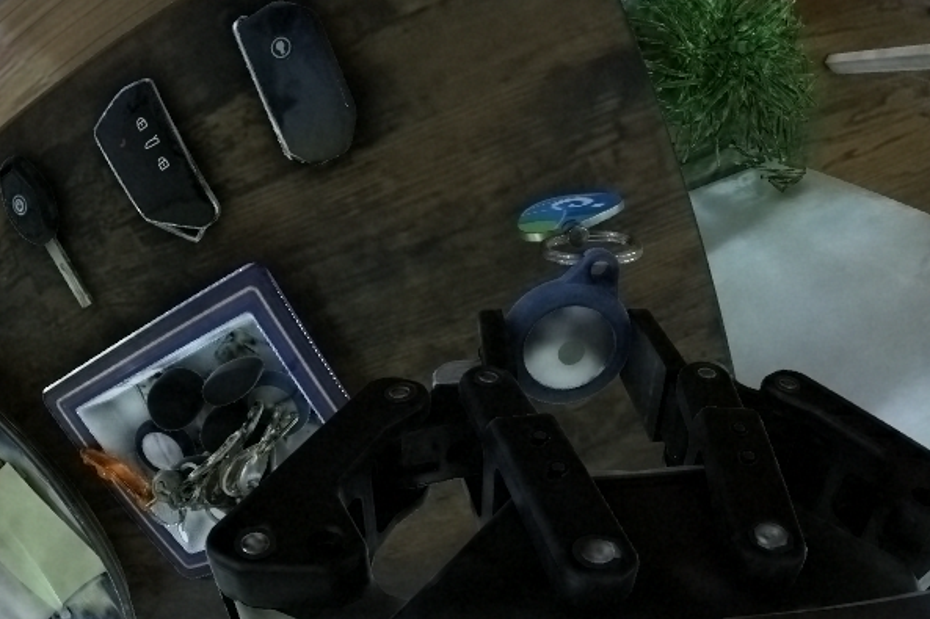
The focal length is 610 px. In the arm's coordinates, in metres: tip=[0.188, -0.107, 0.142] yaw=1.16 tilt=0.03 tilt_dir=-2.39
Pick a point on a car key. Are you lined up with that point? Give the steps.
Car key: at (295, 61)
Going straight down, the gripper lands at: (529, 242)
Offset right in the picture ≈ -0.098 m
Offset up in the picture ≈ 0.080 m
Picture right, in the arm's axes = (cos(yaw), sin(yaw)) = (cos(1.16), sin(1.16)) = (0.399, 0.917)
Picture up, in the arm's axes = (-sin(yaw), cos(yaw)) = (-0.917, 0.399)
Move = offset right * picture right + offset up * picture up = -0.098 * (0.399, 0.917) + 0.080 * (-0.917, 0.399) = (-0.112, -0.058) m
Target = tip + move = (0.188, -0.107) + (-0.112, -0.058) = (0.076, -0.165) m
Distance to move = sqrt((-0.112)^2 + (-0.058)^2) = 0.126 m
Lined up (within 0.02 m)? 0.126 >= 0.02, so no
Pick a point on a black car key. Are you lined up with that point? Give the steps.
Black car key: at (32, 198)
Going straight down, the gripper lands at: (529, 242)
Offset right in the picture ≈ -0.243 m
Offset up in the picture ≈ 0.026 m
Picture right, in the arm's axes = (cos(yaw), sin(yaw)) = (cos(1.16), sin(1.16)) = (0.399, 0.917)
Picture up, in the arm's axes = (-sin(yaw), cos(yaw)) = (-0.917, 0.399)
Move = offset right * picture right + offset up * picture up = -0.243 * (0.399, 0.917) + 0.026 * (-0.917, 0.399) = (-0.121, -0.212) m
Target = tip + move = (0.188, -0.107) + (-0.121, -0.212) = (0.067, -0.319) m
Distance to move = sqrt((-0.121)^2 + (-0.212)^2) = 0.244 m
Lined up (within 0.02 m)? 0.244 >= 0.02, so no
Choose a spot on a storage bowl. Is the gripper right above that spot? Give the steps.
Storage bowl: at (96, 610)
Going straight down, the gripper lands at: (529, 242)
Offset right in the picture ≈ -0.290 m
Offset up in the picture ≈ -0.270 m
Picture right, in the arm's axes = (cos(yaw), sin(yaw)) = (cos(1.16), sin(1.16)) = (0.399, 0.917)
Picture up, in the arm's axes = (-sin(yaw), cos(yaw)) = (-0.917, 0.399)
Move = offset right * picture right + offset up * picture up = -0.290 * (0.399, 0.917) + (-0.270) * (-0.917, 0.399) = (0.132, -0.374) m
Target = tip + move = (0.188, -0.107) + (0.132, -0.374) = (0.320, -0.481) m
Distance to move = sqrt(0.132^2 + (-0.374)^2) = 0.397 m
Lined up (within 0.02 m)? 0.397 >= 0.02, so no
